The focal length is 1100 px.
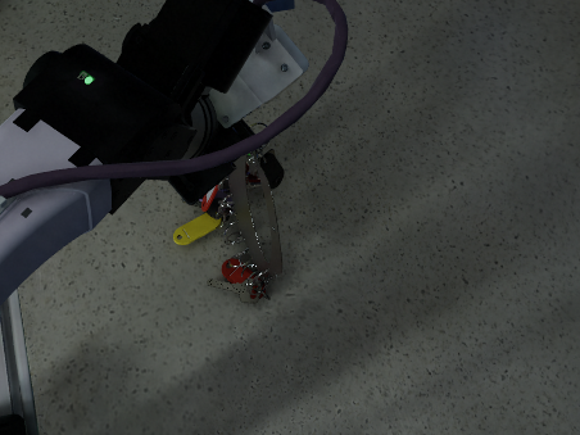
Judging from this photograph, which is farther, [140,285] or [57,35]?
[57,35]

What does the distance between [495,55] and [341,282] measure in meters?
0.33

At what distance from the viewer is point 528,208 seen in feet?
3.64

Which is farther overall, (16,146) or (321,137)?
(321,137)

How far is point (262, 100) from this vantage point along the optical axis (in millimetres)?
761

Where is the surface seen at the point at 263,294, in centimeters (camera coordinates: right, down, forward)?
(-2.5, 7.2, 102.5)

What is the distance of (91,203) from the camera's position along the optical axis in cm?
58.4

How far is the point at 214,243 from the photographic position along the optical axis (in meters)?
1.07

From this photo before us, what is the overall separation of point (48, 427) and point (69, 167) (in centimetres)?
46.4

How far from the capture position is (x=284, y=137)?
1.13 meters

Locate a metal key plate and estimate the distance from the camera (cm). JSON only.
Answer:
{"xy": [248, 288], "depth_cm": 101.9}

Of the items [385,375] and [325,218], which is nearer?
[385,375]

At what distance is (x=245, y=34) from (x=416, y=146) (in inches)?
19.58

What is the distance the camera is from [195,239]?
1058 millimetres

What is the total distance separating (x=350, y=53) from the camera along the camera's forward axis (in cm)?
118.2

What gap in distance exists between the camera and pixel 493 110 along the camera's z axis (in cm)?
116.1

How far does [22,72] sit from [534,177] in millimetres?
541

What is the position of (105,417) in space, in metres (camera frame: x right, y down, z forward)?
(-0.164, 0.178, 0.981)
